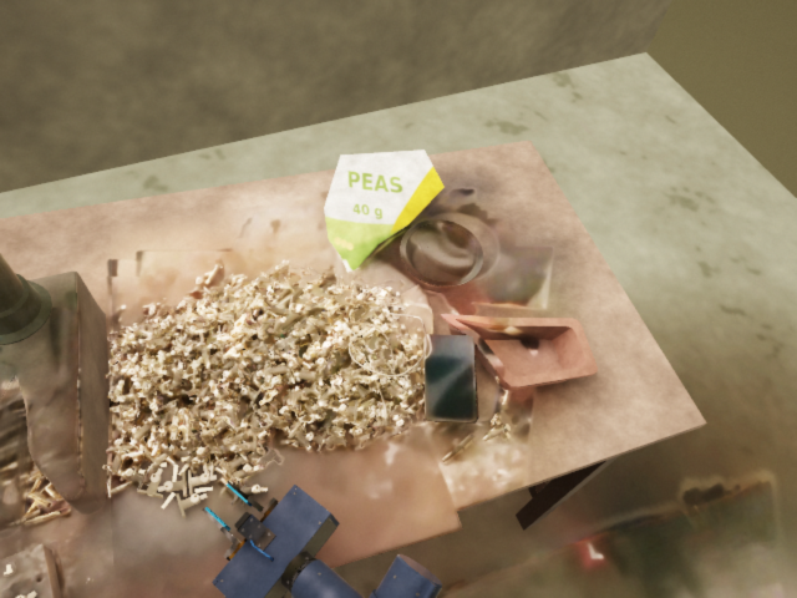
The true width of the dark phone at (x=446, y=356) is 8.7cm.
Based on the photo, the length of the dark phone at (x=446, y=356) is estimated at 14.9cm.
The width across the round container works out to 16.8cm.
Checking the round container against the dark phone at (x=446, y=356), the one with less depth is the dark phone.
